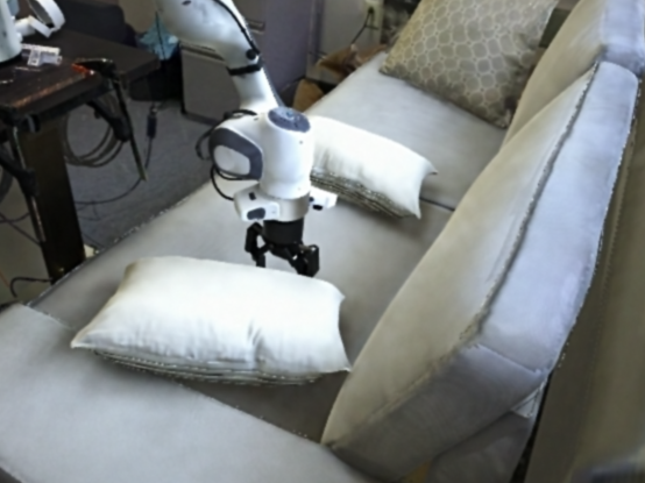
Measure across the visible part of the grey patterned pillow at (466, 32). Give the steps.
True size: about 43.8 cm
Opposite edges: (414, 11), (532, 60)
Size in pixels = sqrt((532 - 414)^2 + (60 - 11)^2) = 128 px
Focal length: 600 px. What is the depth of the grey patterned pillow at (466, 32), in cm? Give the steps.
Depth = focal length * true size / size in pixels = 600 * 43.8 / 128 = 205.3 cm
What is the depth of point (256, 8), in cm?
224.9
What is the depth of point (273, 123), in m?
0.95
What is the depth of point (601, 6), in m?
1.58
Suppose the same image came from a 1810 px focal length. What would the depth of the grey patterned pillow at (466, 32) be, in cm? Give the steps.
Depth = focal length * true size / size in pixels = 1810 * 43.8 / 128 = 619.4 cm
